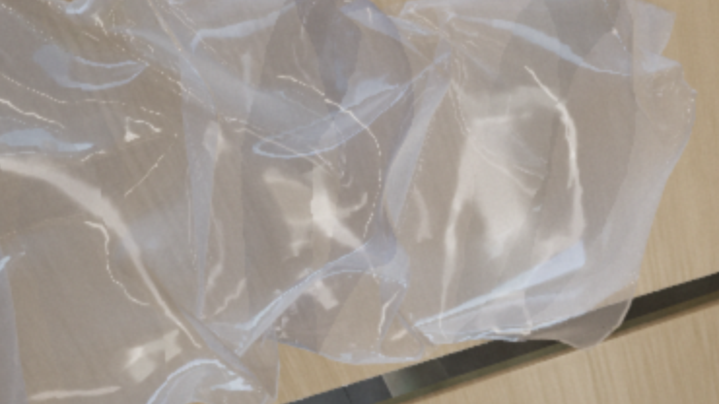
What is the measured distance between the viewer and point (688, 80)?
0.312m

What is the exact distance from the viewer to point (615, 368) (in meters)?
0.365

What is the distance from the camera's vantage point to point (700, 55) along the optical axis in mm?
309

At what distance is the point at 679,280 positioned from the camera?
349mm

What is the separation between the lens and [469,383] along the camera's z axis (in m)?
0.362

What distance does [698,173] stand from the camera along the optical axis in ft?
1.078

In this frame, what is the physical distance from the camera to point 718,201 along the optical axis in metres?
0.335
